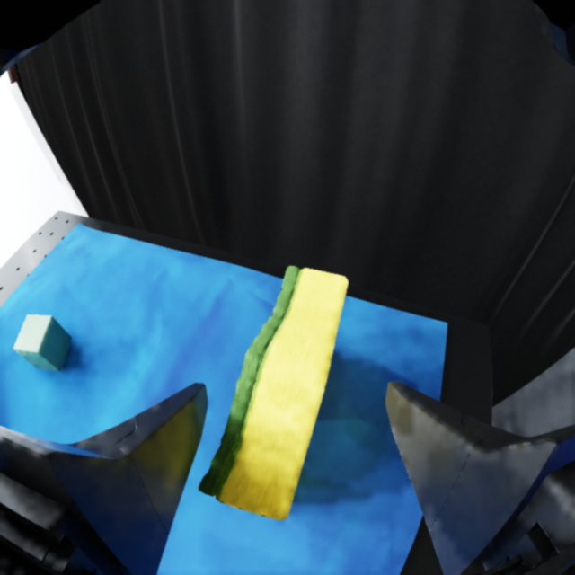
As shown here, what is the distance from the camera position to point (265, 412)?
9.3 cm

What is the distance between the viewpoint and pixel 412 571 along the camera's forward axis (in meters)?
0.096

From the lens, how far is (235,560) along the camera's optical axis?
10.4cm

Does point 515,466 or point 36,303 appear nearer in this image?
point 515,466

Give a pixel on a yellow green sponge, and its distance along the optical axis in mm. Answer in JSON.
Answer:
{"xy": [279, 421], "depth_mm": 92}

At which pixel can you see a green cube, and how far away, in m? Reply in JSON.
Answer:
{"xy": [50, 336], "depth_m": 0.157}

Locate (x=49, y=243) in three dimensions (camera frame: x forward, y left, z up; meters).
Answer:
(0.260, 0.272, 0.051)

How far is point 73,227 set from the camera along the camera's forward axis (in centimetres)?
27.6

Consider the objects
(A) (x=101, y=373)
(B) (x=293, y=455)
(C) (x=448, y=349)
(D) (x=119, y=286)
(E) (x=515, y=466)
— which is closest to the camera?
(E) (x=515, y=466)

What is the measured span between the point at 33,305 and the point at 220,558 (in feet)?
0.826

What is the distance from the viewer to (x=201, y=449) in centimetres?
14.3

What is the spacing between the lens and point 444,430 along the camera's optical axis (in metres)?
0.064

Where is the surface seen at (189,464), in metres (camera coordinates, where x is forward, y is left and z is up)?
(0.081, 0.032, -0.058)

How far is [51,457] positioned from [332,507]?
0.467ft

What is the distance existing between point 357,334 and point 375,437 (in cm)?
7.0

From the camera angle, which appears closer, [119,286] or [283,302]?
[283,302]

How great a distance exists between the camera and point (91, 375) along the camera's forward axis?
0.546 feet

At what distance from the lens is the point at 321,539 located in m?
0.112

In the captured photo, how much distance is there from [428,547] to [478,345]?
0.148 metres
